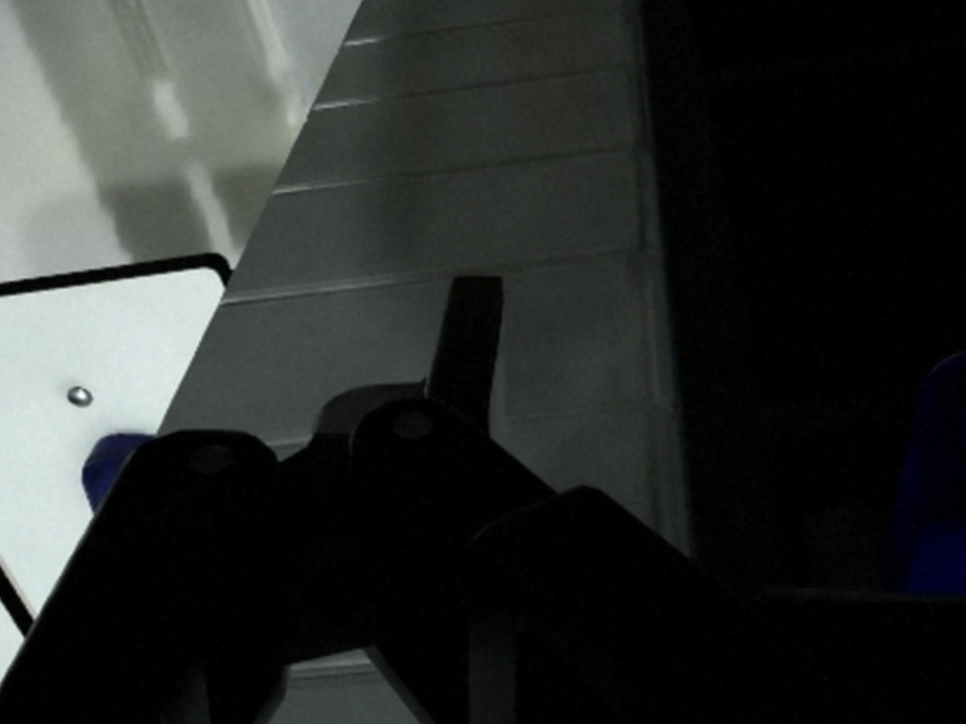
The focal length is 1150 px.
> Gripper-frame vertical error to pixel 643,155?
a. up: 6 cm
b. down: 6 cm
b.
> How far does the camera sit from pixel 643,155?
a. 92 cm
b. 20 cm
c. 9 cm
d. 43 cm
d.
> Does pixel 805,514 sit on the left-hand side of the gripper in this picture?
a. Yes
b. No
b.
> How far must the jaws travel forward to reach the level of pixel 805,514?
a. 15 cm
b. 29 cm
a.
